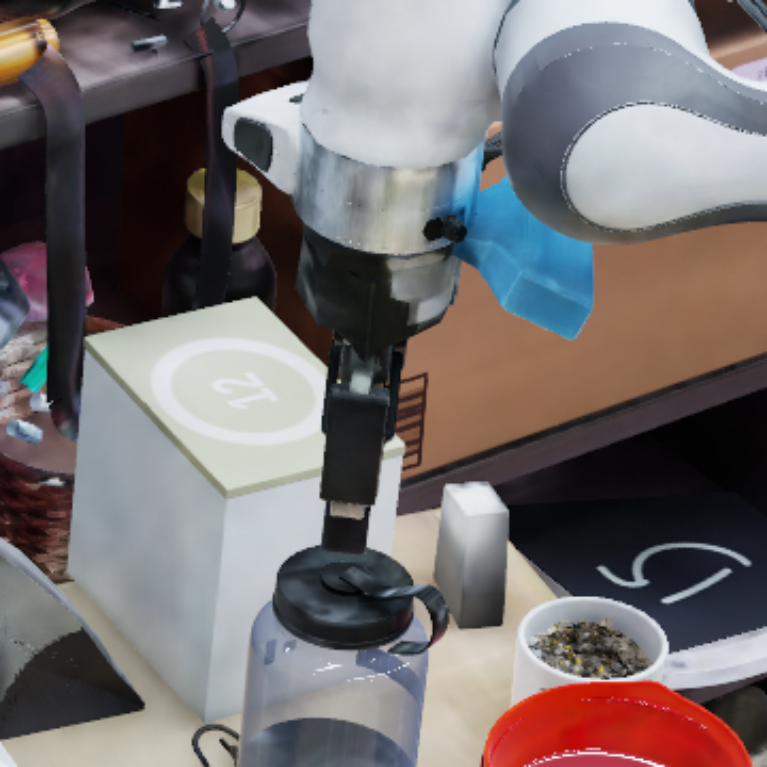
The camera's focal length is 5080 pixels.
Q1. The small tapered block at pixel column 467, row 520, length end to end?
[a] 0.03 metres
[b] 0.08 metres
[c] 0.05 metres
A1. [b] 0.08 metres

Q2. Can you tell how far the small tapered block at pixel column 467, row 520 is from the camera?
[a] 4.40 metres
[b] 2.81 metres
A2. [b] 2.81 metres

